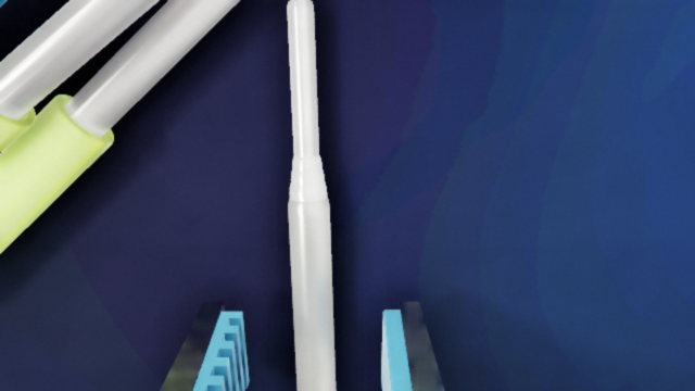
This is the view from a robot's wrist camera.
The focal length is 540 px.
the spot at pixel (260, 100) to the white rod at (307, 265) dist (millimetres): 32
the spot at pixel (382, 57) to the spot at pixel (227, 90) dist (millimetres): 30
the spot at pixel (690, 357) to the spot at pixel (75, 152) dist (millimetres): 127
